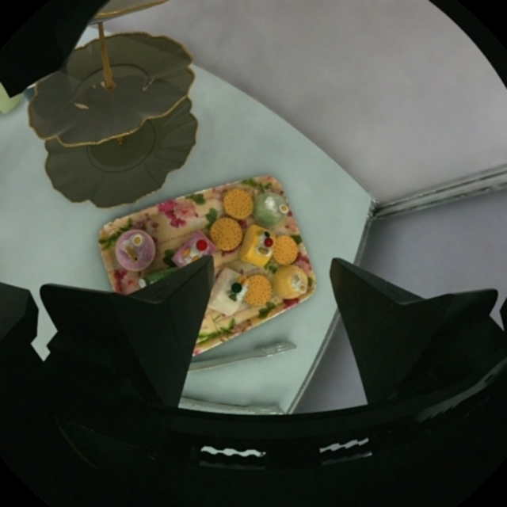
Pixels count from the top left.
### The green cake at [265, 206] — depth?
Depth: 0.327 meters.

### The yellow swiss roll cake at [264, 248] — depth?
Depth: 0.299 meters.

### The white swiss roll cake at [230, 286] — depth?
Depth: 0.282 meters.

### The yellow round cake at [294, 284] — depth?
Depth: 0.326 meters.

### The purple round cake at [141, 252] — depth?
Depth: 0.253 meters.

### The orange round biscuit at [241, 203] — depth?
Depth: 0.335 meters.

